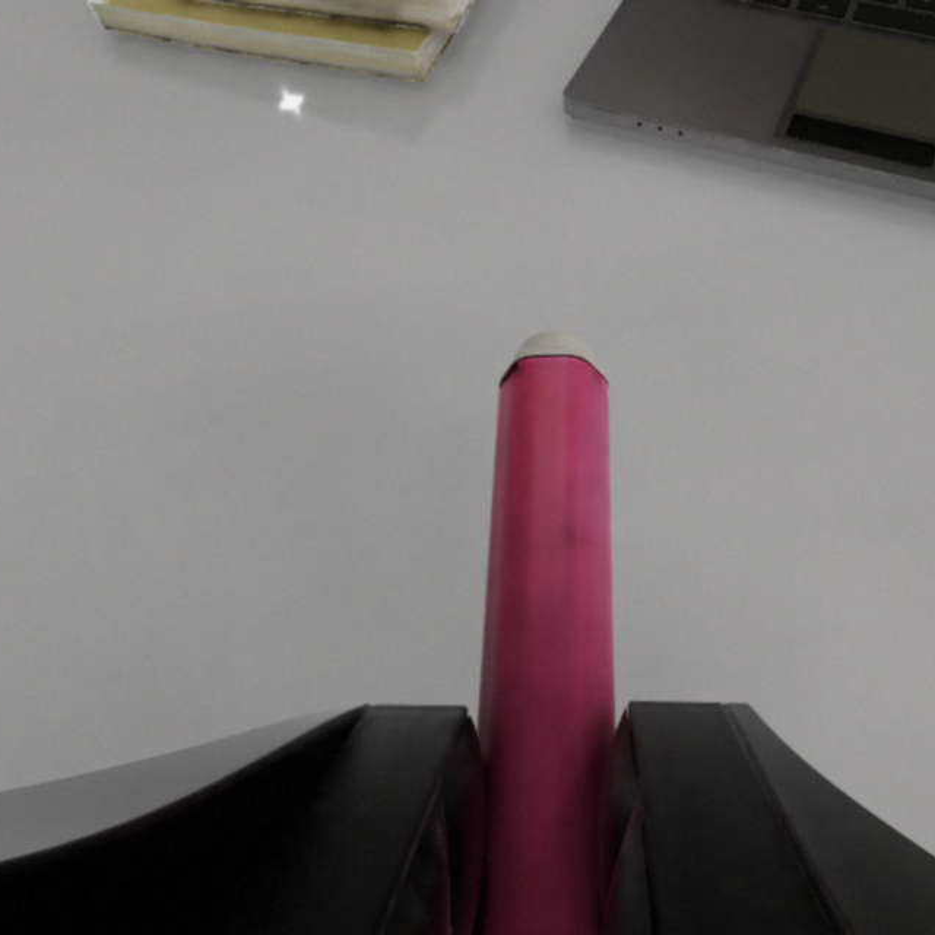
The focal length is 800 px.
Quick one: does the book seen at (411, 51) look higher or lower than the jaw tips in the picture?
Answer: In the picture, the book seen at (411, 51) appears higher than the jaw tips.
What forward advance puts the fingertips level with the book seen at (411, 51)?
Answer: Roughly 238 millimetres ahead of the tips.
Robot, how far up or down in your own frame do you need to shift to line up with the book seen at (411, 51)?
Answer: Roughly 193 millimetres up.
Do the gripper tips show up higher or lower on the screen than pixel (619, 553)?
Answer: In the 2D image, the gripper tips appear lower than pixel (619, 553).
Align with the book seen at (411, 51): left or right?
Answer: Left.
